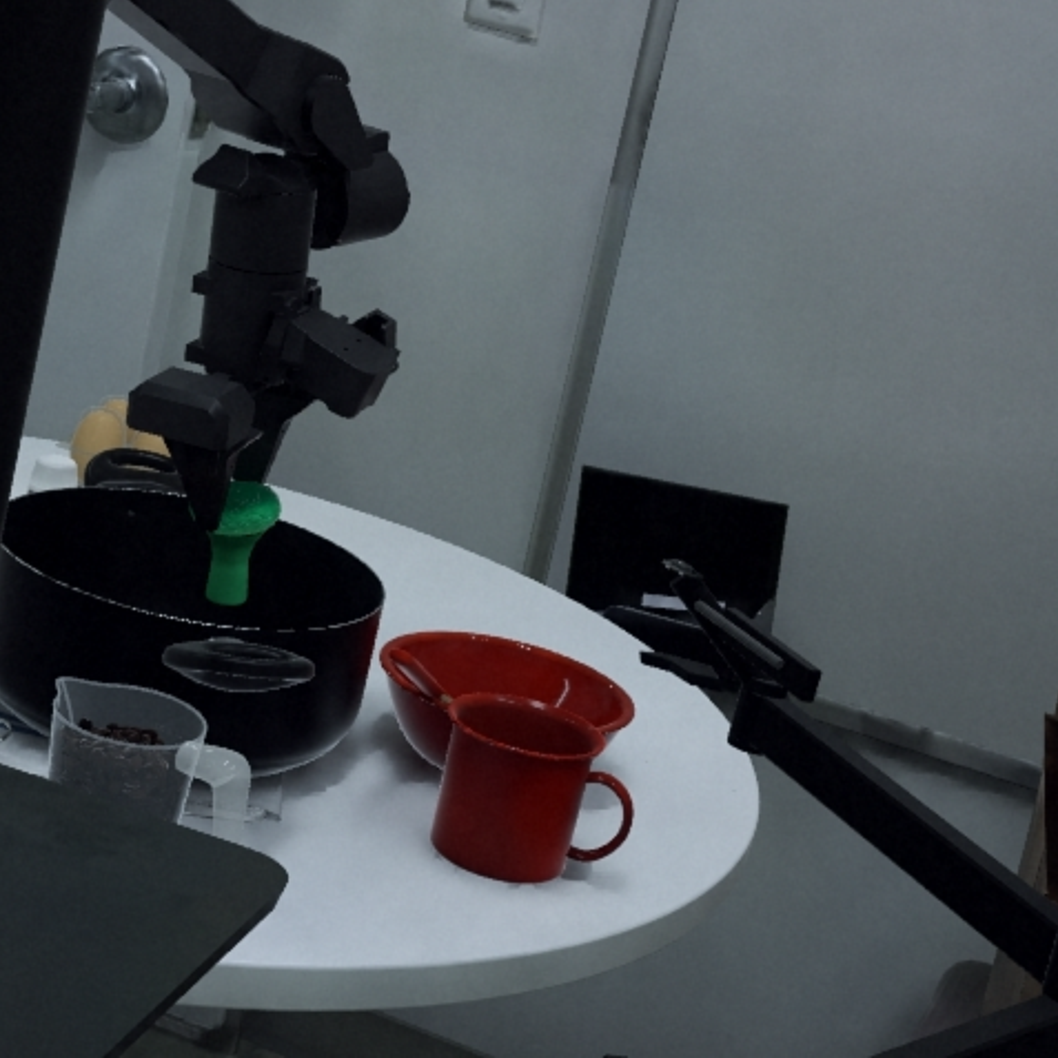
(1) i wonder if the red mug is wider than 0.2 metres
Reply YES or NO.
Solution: NO
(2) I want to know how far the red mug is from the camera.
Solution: Its depth is about 1.36 metres.
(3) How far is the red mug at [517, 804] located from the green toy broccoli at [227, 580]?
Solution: The distance is about 0.22 metres.
